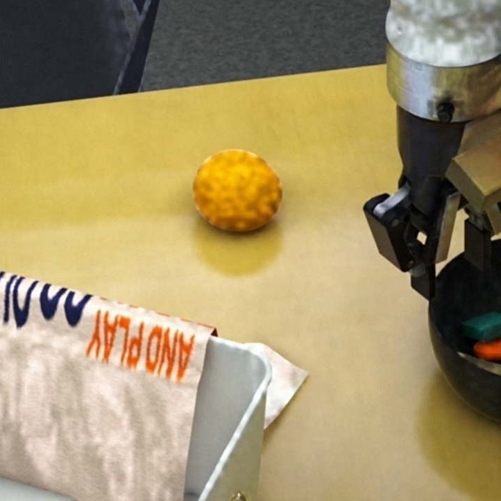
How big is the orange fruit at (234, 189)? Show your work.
Actual size: about 7.4 cm
Edges: (205, 160), (267, 222)
Apparent size = sqrt((267 - 205)^2 + (222 - 160)^2) = 88 px
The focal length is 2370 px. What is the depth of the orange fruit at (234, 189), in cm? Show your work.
Depth = focal length * actual size / apparent size = 2370 * 7.4 / 88 = 199.3 cm
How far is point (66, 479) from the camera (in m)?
1.778
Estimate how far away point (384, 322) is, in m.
1.932
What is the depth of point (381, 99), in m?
2.165
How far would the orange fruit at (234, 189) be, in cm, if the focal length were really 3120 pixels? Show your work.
Depth = focal length * actual size / apparent size = 3120 * 7.4 / 88 = 262.4 cm
